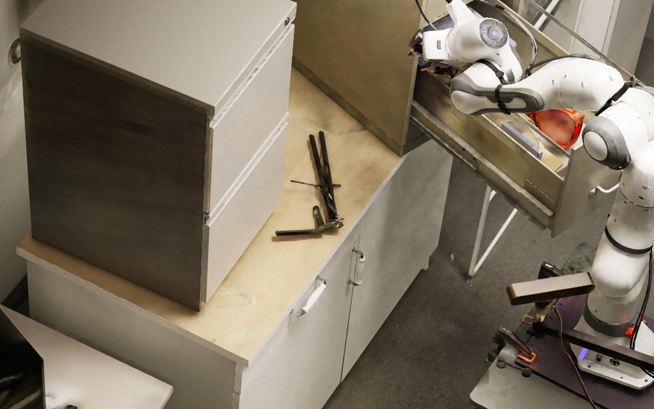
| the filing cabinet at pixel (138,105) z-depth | 13.4 ft |
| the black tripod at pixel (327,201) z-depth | 15.4 ft |
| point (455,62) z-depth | 14.3 ft |
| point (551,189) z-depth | 14.7 ft |
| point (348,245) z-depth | 15.9 ft |
